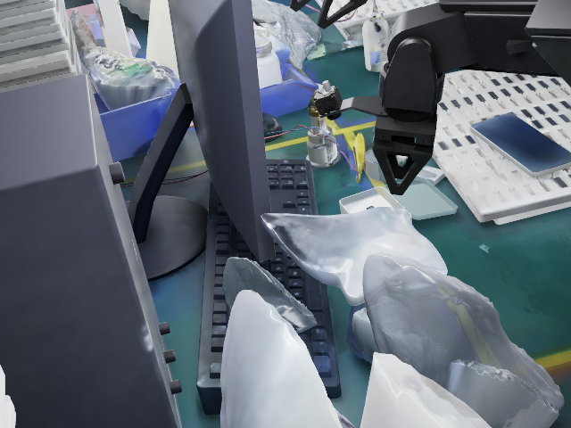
[INFO] the dark blue phone at (539, 155) camera depth: 43.9 inches
[INFO] the spot at pixel (193, 73) camera depth: 36.5 inches
[INFO] the spot at pixel (219, 252) camera depth: 40.0 inches
[INFO] the spot at pixel (111, 258) camera depth: 25.8 inches
[INFO] the spot at pixel (24, 31) camera depth: 48.0 inches
[INFO] the spot at pixel (50, 403) camera depth: 28.0 inches
[INFO] distance from camera to the spot at pixel (161, 201): 46.8 inches
[INFO] camera range to the spot at pixel (35, 35): 48.3 inches
